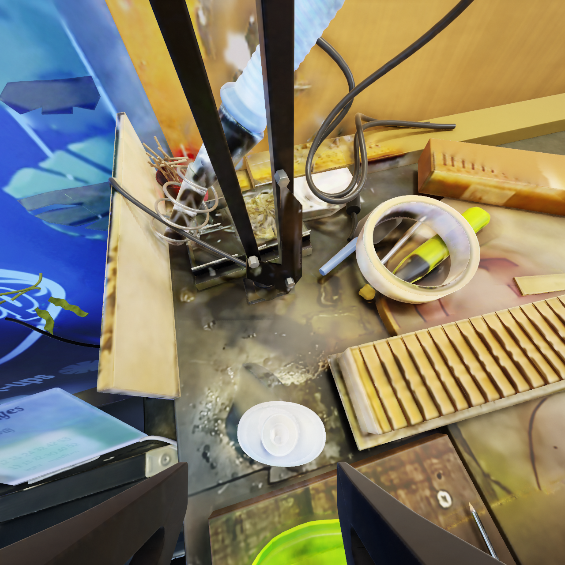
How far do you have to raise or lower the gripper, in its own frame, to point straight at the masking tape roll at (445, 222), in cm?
up 12.0
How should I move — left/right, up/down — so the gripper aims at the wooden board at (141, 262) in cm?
left 10.2, up 8.1
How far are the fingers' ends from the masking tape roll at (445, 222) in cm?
23.5
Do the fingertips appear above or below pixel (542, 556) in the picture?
above
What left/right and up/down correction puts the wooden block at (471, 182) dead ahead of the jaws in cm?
right 20.6, up 17.3
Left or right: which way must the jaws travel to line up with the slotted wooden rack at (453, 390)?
right
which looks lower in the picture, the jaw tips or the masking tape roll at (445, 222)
the jaw tips
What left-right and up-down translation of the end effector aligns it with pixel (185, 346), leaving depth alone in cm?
left 7.9, up 1.1
